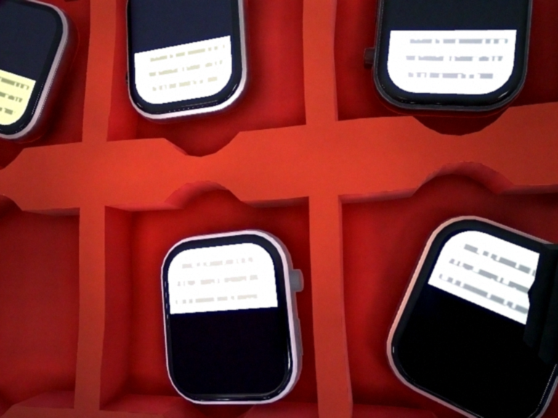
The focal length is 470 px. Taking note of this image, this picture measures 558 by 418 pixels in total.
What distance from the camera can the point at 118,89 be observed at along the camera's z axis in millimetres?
151

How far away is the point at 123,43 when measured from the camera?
0.153 meters

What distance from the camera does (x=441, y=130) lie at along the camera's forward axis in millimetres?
147

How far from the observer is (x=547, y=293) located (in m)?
0.069

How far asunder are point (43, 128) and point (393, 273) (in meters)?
0.129

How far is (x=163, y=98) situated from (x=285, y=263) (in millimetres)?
66

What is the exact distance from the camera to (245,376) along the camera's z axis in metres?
0.136

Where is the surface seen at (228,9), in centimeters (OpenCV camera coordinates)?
(-1.6, -6.3, 14.7)

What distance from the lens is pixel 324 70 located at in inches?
5.35

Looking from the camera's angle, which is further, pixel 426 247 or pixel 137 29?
pixel 137 29

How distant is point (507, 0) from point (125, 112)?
4.72 inches

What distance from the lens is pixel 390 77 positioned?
0.456ft

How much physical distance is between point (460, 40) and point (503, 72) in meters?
0.015

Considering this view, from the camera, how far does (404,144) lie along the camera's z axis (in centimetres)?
13.0

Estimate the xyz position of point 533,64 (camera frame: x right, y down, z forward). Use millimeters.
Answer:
(75, -43, 143)

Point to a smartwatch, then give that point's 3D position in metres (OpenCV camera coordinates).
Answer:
(254, 337), at (-0.007, 0.037, 0.136)

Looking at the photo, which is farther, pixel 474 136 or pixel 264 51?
pixel 264 51
